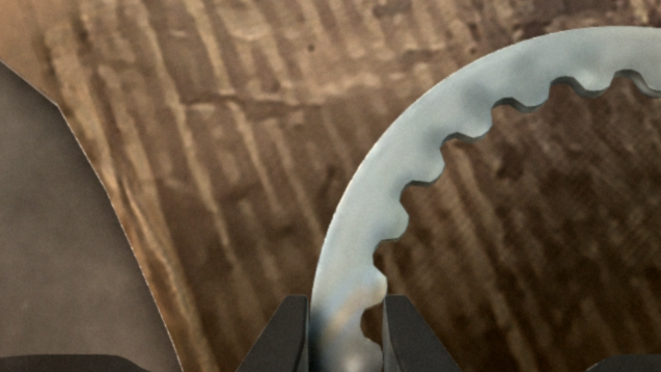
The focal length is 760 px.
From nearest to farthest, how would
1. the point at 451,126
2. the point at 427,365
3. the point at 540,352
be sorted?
the point at 427,365 → the point at 451,126 → the point at 540,352

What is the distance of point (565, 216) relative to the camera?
193 mm

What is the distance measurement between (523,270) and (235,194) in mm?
75

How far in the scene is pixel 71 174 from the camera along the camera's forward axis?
0.675ft

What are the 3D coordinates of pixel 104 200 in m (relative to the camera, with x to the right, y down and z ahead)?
(-0.061, 0.004, 0.204)

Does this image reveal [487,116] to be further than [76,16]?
No

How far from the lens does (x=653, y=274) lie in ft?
0.624

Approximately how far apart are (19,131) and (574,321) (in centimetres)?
15.5

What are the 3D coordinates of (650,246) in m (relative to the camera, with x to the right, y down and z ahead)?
(0.081, 0.015, 0.192)

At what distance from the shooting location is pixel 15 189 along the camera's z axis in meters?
0.205

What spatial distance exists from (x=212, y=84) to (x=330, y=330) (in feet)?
0.278

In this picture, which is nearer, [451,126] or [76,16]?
[451,126]

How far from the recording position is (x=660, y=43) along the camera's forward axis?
0.508ft

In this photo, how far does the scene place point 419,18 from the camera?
205 millimetres

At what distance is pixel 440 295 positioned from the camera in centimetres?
18.7

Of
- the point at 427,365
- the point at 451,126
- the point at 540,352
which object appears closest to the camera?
the point at 427,365

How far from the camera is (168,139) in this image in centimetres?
19.5

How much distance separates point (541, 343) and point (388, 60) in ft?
0.269

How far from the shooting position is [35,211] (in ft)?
0.666

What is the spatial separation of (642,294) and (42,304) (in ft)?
0.501

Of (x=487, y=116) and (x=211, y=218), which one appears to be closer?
(x=487, y=116)

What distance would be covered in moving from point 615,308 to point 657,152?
4.3 cm

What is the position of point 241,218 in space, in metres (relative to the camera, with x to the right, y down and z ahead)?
(-0.022, 0.008, 0.190)
